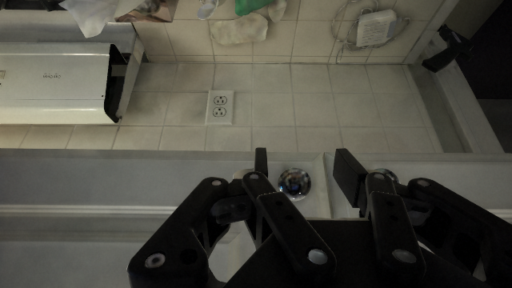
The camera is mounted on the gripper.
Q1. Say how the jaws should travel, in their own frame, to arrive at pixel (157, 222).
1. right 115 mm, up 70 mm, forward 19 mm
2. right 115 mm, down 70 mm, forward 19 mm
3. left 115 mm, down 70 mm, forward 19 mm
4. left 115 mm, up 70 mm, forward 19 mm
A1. 3

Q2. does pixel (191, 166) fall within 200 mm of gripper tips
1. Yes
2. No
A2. 1

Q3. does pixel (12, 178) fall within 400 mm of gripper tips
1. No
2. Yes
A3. 2

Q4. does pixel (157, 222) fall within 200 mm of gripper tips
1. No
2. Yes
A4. 2

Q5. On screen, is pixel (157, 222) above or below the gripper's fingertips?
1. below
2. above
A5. 1

